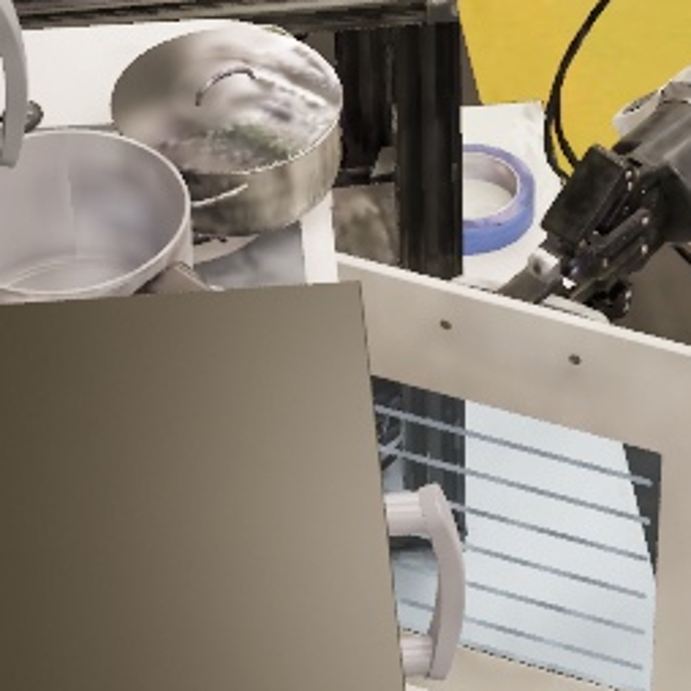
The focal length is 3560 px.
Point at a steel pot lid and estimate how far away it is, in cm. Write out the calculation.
Pixel: (265, 102)
Endpoints: (111, 100), (342, 100)
Size in the image = 342 − 111 = 231 px
Physical size ≈ 12.0 cm
Depth = focal length × physical size ÷ size in the image = 3560 × 12.0 ÷ 231 = 184.9 cm
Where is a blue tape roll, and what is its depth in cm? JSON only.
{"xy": [515, 218], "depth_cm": 265.6}
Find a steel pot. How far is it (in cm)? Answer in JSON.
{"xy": [308, 172], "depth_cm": 185.7}
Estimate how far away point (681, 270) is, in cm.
398.9
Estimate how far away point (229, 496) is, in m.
1.200
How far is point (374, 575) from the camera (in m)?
1.177
